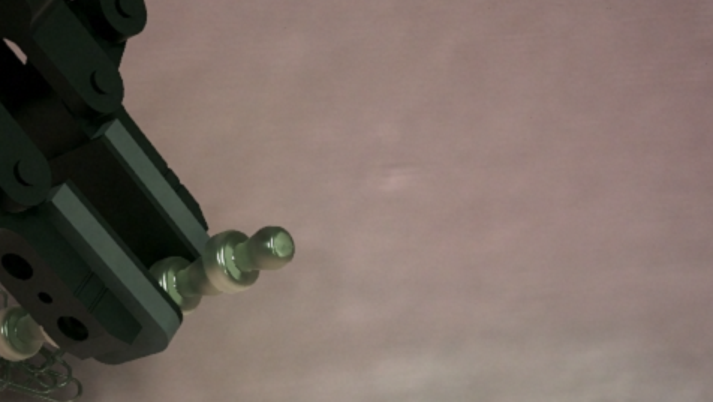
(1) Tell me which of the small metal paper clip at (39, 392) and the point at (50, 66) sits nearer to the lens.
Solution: point at (50, 66)
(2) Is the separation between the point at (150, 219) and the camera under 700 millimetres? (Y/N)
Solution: Y
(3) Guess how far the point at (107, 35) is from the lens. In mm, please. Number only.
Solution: 303
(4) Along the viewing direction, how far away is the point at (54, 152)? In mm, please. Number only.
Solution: 301
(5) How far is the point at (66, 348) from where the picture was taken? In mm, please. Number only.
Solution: 294
